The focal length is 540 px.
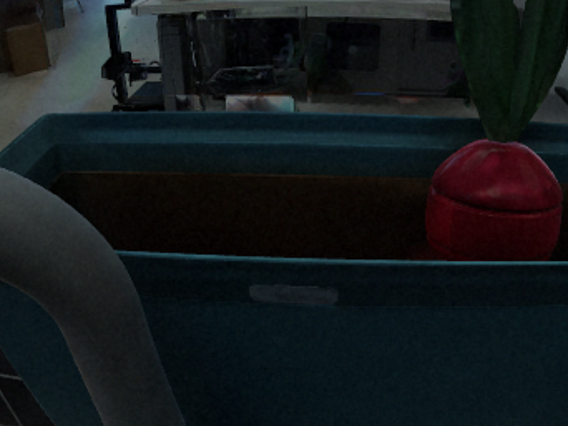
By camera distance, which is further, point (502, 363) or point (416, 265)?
point (502, 363)

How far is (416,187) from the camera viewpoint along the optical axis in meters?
0.217

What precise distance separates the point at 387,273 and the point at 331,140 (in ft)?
0.309

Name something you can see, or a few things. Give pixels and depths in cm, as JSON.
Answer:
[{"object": "red radish", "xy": [469, 188], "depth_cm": 16.5}, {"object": "gray faucet spout", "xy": [107, 310], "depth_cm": 10.6}]

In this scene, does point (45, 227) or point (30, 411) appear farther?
point (30, 411)

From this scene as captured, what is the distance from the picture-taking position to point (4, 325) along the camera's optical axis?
0.566 feet

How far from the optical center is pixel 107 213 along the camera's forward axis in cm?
23.8

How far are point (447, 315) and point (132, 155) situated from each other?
0.147 meters

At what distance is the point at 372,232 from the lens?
0.746ft

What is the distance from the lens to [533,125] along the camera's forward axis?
207 mm

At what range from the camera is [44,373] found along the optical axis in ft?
0.612

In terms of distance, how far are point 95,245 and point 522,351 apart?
12.8 cm

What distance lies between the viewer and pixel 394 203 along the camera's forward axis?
0.725 ft

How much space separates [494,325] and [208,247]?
5.21 inches

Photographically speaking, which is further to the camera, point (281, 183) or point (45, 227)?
point (281, 183)

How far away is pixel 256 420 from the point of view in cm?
18.7

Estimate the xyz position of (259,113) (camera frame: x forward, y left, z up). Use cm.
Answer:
(21.9, 1.0, 4.0)

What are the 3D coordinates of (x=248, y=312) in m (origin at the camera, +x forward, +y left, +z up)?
(0.153, 0.010, -0.028)
